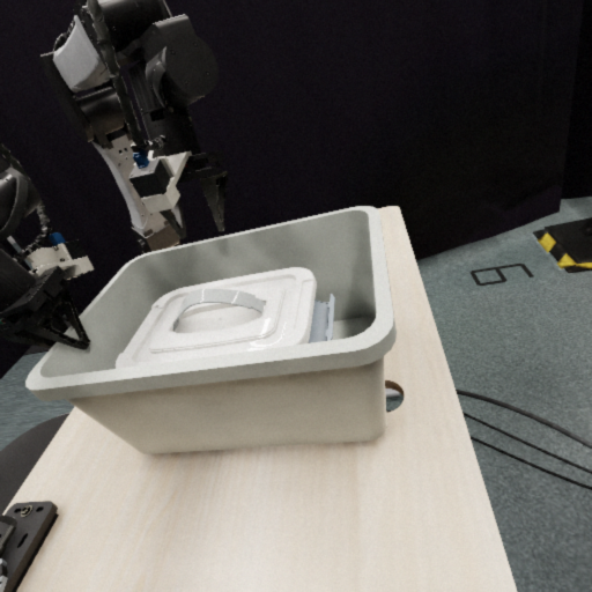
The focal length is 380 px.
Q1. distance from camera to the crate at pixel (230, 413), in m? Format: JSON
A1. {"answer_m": 0.41}

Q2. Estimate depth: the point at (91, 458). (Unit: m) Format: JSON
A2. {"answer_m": 0.54}

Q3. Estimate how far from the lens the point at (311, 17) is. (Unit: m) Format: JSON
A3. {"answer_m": 1.28}

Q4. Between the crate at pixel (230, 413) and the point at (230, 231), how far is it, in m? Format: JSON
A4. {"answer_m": 1.60}

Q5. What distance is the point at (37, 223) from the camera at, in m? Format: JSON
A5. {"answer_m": 1.92}

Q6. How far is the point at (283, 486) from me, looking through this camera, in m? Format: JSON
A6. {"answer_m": 0.42}

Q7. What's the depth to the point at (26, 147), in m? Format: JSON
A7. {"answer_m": 1.67}

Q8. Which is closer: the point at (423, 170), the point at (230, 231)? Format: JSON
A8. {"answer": "point at (423, 170)"}

